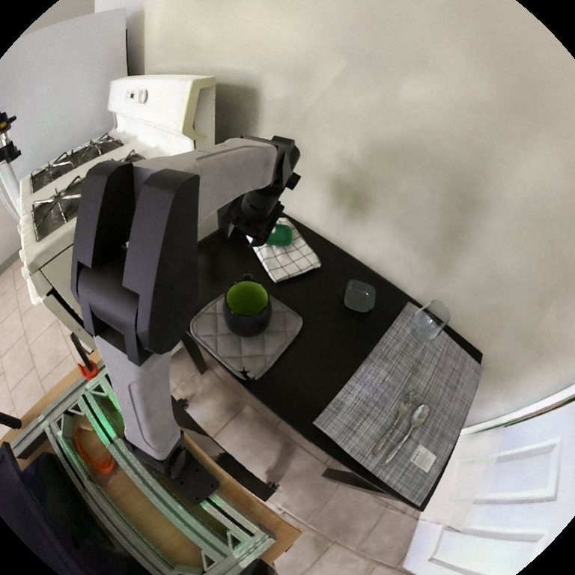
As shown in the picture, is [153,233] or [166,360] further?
[166,360]

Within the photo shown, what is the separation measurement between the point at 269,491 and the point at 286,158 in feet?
3.682

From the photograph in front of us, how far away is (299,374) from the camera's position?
52.3 centimetres

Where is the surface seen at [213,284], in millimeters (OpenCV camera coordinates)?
(-189, -9, 632)

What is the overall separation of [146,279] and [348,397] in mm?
491

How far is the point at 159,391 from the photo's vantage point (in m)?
0.215

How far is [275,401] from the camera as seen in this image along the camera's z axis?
1.577 feet

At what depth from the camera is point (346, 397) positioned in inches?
19.70

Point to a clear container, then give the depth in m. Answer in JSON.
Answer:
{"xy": [365, 299], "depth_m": 0.666}

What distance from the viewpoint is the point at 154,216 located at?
12.1 cm

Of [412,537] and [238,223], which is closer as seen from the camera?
[238,223]

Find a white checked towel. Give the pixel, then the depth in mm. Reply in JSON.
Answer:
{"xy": [290, 263], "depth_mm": 692}

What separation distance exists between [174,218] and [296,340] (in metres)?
0.479

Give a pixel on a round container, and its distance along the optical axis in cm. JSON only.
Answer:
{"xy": [246, 322], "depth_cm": 46.7}

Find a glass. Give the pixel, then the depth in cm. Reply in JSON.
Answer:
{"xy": [427, 317], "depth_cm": 54.4}

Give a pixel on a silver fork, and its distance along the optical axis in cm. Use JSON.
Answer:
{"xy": [378, 445], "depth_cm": 43.7}

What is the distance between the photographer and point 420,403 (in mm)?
504

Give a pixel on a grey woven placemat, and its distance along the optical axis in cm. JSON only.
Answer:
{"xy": [437, 382], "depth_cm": 54.0}

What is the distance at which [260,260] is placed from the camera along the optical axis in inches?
27.35

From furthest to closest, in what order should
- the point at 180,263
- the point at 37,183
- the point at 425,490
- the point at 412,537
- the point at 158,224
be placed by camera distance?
the point at 412,537 > the point at 37,183 > the point at 425,490 > the point at 180,263 > the point at 158,224

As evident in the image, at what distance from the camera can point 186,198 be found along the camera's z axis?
0.129 meters

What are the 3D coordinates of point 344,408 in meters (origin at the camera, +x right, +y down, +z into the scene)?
(0.119, 0.255, 0.484)

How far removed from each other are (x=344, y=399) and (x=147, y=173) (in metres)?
0.523
